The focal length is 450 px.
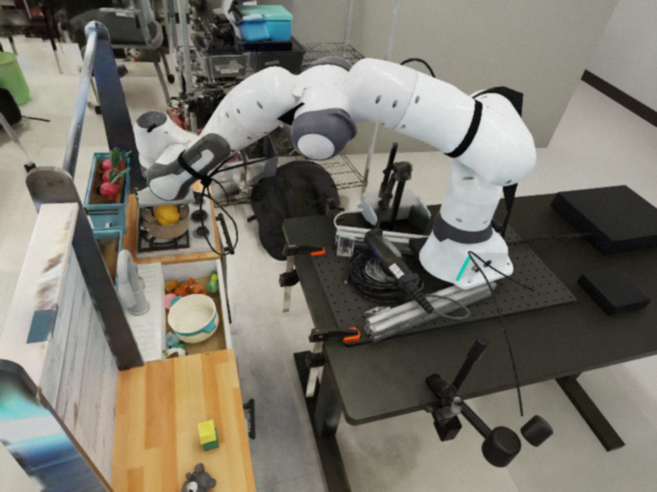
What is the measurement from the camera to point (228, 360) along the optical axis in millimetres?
1030

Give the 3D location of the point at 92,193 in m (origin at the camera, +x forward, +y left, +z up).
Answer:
(1.196, 0.633, 0.141)

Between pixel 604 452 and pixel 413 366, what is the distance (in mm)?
1143

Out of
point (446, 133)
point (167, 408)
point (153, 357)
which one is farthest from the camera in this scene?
point (153, 357)

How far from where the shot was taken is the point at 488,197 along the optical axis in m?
0.896

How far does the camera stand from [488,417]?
1.626m

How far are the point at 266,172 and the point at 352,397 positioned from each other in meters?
1.709

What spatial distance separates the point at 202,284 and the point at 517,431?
1.221 m

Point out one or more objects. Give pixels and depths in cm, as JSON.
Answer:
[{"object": "tap spout", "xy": [126, 288], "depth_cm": 93.8}, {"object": "orange plush toy", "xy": [192, 285], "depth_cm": 120.5}, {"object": "grey plush toy", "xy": [204, 480], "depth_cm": 81.0}, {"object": "chair", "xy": [144, 34], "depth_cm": 272.2}, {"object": "enabling switch", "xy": [394, 265], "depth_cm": 101.0}]

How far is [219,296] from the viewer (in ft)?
4.174

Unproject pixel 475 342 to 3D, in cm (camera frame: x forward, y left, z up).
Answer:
(71.8, -23.6, -15.6)

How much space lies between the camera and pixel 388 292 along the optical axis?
41.28 inches

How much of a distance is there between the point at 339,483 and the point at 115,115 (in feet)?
4.181

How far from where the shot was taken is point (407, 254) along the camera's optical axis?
115.5 cm

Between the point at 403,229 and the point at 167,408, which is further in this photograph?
the point at 403,229

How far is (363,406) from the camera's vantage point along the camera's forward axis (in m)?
0.837

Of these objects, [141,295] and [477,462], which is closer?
[141,295]

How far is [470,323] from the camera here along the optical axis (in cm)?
101.5
